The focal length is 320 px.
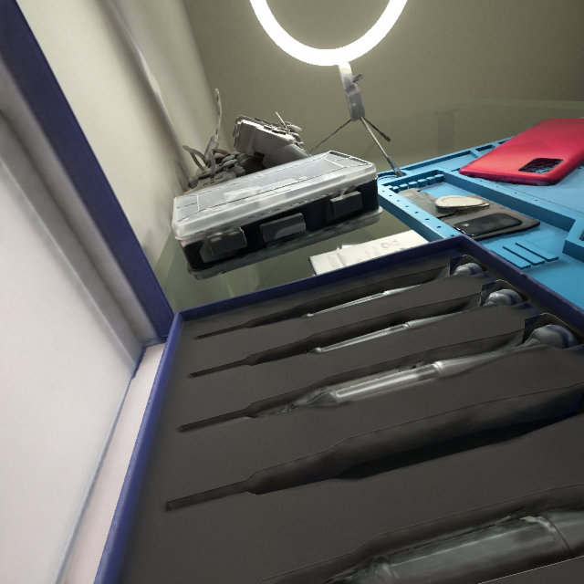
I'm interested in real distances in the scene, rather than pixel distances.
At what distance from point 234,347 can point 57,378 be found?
2.50 inches

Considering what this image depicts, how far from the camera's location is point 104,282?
0.535ft

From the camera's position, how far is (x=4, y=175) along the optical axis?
115 mm

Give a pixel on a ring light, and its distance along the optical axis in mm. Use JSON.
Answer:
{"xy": [327, 58], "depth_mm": 347}

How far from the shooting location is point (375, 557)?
79mm

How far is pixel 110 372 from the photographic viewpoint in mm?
148

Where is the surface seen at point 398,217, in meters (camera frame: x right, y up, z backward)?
(0.084, 0.059, -0.256)

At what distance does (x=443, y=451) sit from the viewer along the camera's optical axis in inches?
3.92

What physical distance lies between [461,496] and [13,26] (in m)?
0.20

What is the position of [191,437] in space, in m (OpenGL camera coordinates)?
(-0.033, -0.047, -0.106)

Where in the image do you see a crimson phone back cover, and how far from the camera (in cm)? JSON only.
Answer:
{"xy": [564, 135], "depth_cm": 30.2}

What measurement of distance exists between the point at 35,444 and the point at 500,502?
12.8cm

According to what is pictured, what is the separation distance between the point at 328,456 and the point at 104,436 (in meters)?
0.10

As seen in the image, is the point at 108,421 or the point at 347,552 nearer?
the point at 347,552

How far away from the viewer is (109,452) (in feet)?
0.43

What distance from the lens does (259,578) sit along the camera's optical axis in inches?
2.81

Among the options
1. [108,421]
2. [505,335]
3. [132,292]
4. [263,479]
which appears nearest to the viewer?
[263,479]

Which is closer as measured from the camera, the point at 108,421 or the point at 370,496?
the point at 370,496

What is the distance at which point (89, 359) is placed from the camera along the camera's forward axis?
13.5 centimetres

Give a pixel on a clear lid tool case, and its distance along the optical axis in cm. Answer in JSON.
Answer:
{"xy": [296, 193], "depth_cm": 22.8}
